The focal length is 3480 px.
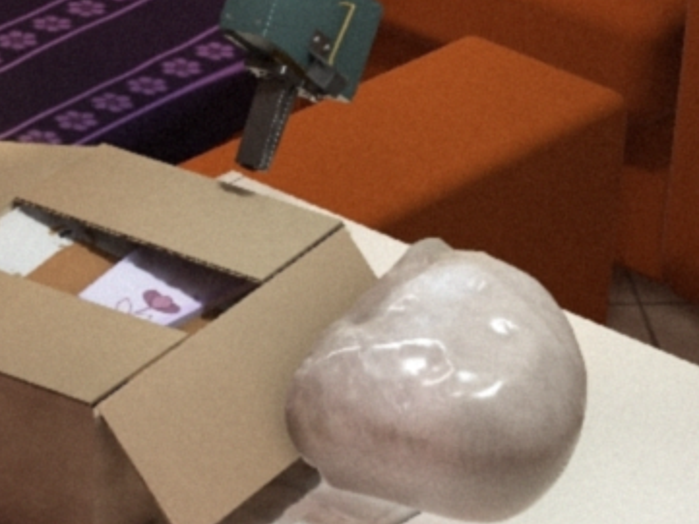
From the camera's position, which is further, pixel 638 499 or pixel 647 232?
pixel 647 232

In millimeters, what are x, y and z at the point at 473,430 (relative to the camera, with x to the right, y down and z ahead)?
(88, 119, 2464)

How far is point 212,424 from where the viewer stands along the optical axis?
2477mm

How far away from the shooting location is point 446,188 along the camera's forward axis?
3.826 metres

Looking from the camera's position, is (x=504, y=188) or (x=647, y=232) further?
(x=647, y=232)

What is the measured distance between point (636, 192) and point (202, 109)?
640mm

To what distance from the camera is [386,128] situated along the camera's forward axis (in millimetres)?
3931

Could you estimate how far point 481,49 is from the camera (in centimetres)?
413.1

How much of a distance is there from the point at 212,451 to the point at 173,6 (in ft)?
5.634

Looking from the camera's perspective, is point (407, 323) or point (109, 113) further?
point (109, 113)

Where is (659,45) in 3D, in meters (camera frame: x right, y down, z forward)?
(0.371, -0.260, 4.167)

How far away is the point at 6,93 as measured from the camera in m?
3.892

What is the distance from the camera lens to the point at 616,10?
4.177 metres

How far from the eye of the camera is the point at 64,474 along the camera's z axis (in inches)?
96.11

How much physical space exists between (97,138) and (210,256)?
122.5 centimetres

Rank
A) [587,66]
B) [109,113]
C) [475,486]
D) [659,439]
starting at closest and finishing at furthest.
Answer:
[475,486]
[659,439]
[109,113]
[587,66]

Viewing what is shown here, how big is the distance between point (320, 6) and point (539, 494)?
1.426 feet

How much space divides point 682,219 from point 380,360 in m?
1.780

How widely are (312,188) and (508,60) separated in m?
0.419

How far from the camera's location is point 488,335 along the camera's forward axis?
2.533 m

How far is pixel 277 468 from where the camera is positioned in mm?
2505

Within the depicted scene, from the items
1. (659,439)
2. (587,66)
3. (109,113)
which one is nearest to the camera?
(659,439)

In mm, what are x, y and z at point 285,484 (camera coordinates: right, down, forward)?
(-47, 165, 2577)
